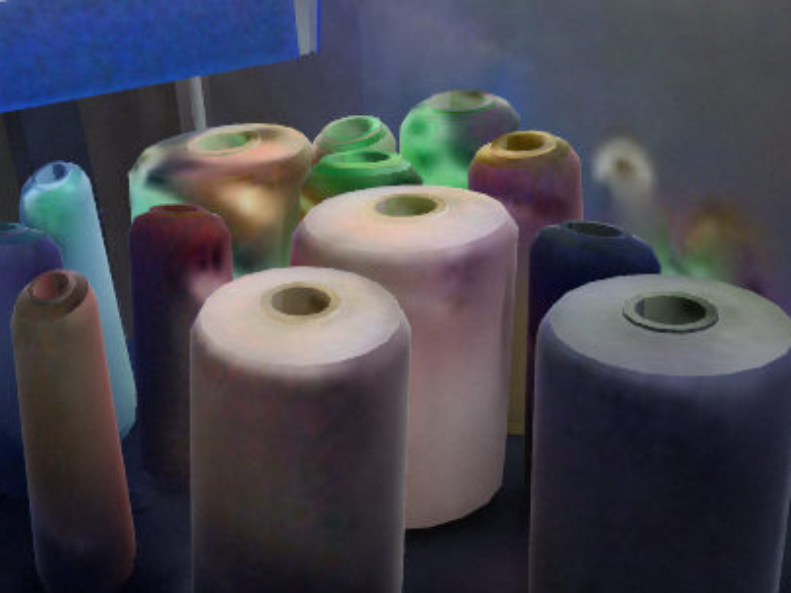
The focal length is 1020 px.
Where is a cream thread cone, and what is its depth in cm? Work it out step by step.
Location: (277, 494)
Edge pixels: (190, 468), (407, 468)
Span in the image = 407 - 190 = 217 px
True span ≈ 5.7 cm
Distance from the camera = focal length × true span / span in the image = 1020 × 5.7 / 217 = 26.8 cm
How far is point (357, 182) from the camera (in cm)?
33.8
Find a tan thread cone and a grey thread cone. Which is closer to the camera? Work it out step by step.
Tan thread cone: pixel (96, 548), depth ≈ 29.5 cm
Grey thread cone: pixel (680, 464), depth ≈ 22.9 cm
Depths: 22.9 < 29.5
Answer: grey thread cone
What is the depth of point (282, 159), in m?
0.36
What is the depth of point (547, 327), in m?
0.24
